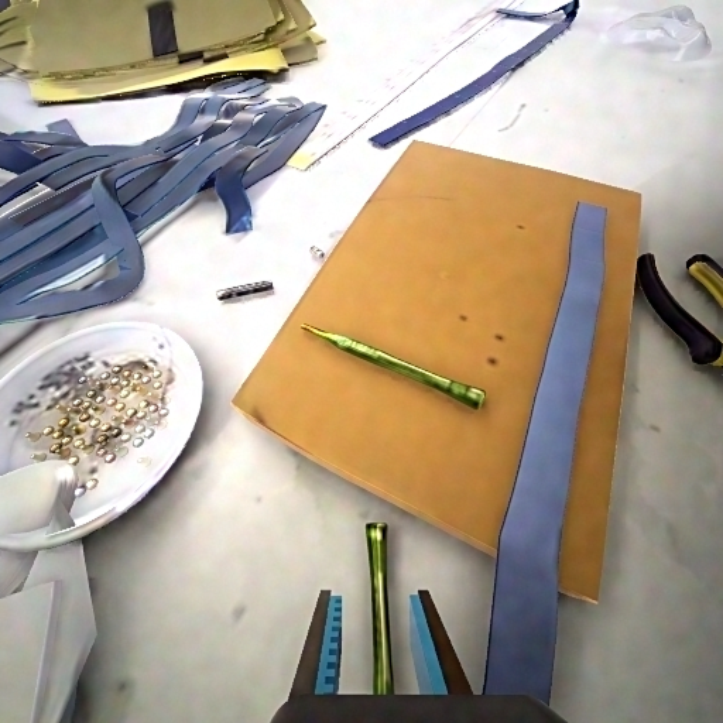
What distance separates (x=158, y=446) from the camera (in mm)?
159

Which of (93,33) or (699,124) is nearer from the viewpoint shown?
(699,124)

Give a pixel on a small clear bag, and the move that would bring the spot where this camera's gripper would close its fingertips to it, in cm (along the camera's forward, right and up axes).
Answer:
[678,28], offset (33.4, 44.5, 55.6)

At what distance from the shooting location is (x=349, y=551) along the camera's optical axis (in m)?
0.137

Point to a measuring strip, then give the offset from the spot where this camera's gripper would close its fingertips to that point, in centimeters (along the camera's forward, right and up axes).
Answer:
[336,137], offset (21.3, -3.0, 31.4)

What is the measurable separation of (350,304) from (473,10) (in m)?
0.692

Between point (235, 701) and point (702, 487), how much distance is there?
225mm

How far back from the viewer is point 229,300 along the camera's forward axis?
0.210m

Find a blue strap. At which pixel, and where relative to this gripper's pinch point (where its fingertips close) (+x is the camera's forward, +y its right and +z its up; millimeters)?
(514, 593), offset (10, 51, 1)

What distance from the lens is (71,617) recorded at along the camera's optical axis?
11.5cm

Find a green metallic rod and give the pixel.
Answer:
(381,640)

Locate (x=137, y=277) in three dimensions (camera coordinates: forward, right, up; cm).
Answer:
(22.0, -16.1, 6.0)

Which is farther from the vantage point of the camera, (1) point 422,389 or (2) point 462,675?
(1) point 422,389

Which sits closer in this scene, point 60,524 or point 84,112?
point 60,524

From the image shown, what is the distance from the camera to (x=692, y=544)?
0.137 meters

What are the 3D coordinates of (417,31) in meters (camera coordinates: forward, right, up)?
(0.475, 0.086, 0.511)

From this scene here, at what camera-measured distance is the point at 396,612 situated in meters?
0.127

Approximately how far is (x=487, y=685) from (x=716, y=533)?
0.130 meters

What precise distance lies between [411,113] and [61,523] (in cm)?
44.5

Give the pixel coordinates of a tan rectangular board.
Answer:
[465, 247]

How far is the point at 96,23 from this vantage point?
15.71 inches

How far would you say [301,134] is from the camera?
1.032ft
